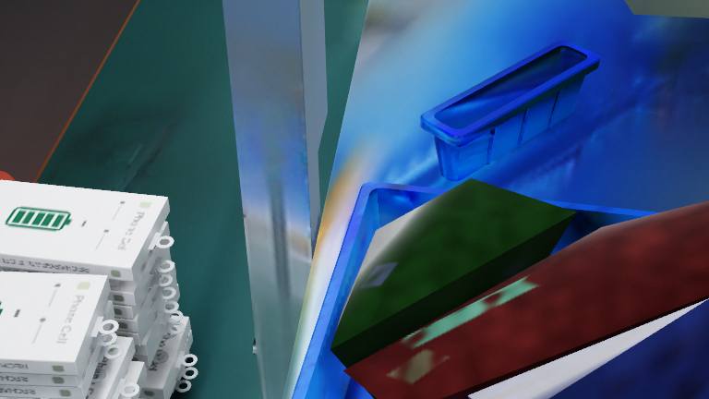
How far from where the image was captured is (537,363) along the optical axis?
1.555 ft

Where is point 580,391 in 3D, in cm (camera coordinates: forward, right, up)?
(40.9, 8.5, -7.2)

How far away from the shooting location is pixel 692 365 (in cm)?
44.6

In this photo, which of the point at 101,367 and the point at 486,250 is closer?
the point at 486,250

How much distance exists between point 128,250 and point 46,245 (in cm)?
5.7

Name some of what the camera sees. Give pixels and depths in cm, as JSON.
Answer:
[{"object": "blue bin", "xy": [551, 95], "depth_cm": 71.6}]

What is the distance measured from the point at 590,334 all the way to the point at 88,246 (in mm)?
385

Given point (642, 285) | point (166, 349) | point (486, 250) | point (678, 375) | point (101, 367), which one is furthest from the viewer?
point (166, 349)

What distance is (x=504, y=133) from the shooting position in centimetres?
70.0

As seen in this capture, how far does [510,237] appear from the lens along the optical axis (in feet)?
1.732

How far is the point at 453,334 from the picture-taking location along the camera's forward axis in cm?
49.4

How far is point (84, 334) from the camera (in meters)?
0.668

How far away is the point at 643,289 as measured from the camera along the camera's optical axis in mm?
485

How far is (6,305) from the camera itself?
0.690 meters

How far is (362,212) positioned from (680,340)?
0.193 m

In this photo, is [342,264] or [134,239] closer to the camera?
[342,264]

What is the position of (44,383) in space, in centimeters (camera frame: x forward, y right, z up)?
(66.8, -19.0, -11.3)

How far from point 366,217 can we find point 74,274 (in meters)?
0.233
